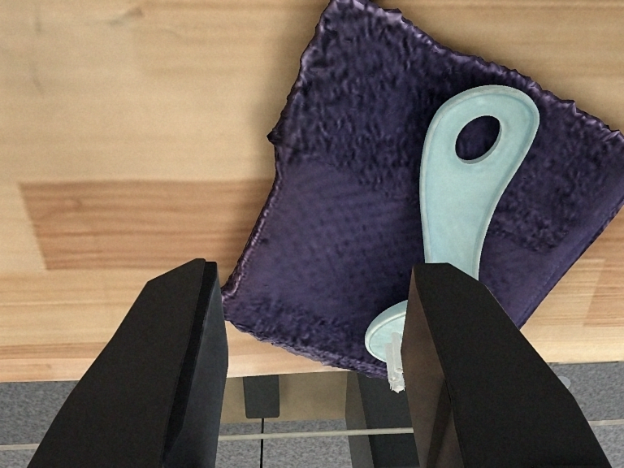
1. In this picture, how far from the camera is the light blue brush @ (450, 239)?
about 14.6 cm
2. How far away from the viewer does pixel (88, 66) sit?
about 13.3 cm
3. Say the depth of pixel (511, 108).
about 12.8 cm
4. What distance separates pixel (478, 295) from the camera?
about 8.2 cm
